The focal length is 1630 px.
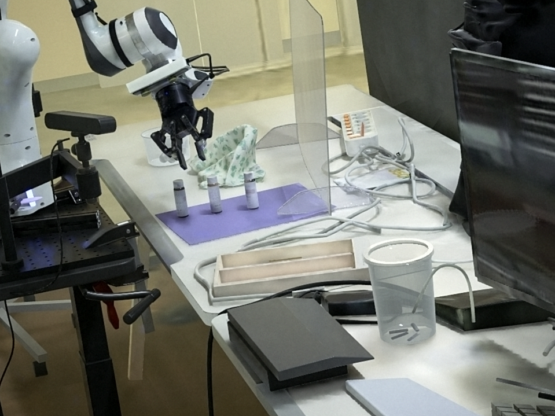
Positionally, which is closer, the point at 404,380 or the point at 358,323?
the point at 404,380

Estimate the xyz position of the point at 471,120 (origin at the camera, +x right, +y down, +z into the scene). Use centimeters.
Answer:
(28.5, -12.8, 239.3)

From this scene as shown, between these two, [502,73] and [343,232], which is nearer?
[502,73]

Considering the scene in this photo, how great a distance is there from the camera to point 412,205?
3247mm

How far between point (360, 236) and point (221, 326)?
474 millimetres

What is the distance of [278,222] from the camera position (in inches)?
127.72

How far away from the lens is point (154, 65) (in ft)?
10.95

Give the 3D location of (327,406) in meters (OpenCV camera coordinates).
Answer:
(0.071, 0.284, 2.338)

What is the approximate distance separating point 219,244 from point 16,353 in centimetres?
183.0

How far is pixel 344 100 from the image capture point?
4229 mm

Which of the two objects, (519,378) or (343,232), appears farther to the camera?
(343,232)

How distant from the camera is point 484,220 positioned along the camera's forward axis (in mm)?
2432

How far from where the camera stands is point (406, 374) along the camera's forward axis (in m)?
2.41

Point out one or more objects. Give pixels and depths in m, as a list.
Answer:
- power strip cable (372, 192): 3.324 m
- dark wedge-topped box (291, 329): 2.504 m
- clear countertop shield (305, 73): 3.501 m

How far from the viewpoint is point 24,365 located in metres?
4.73

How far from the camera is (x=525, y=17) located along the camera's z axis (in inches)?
112.75

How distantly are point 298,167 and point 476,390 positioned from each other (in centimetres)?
138.4

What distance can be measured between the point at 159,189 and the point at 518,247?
1.40 meters
